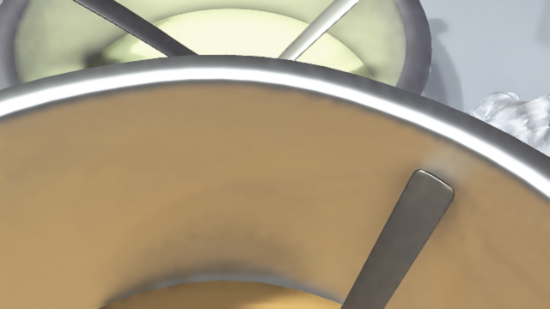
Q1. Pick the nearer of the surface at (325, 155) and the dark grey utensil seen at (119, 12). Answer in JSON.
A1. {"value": "surface at (325, 155)"}

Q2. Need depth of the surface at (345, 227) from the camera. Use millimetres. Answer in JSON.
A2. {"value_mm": 299}

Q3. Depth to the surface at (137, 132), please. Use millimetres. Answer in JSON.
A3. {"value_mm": 263}

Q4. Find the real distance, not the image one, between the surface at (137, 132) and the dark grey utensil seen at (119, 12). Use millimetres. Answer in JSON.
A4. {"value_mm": 205}

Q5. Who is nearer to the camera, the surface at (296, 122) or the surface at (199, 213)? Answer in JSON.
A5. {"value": "surface at (296, 122)"}

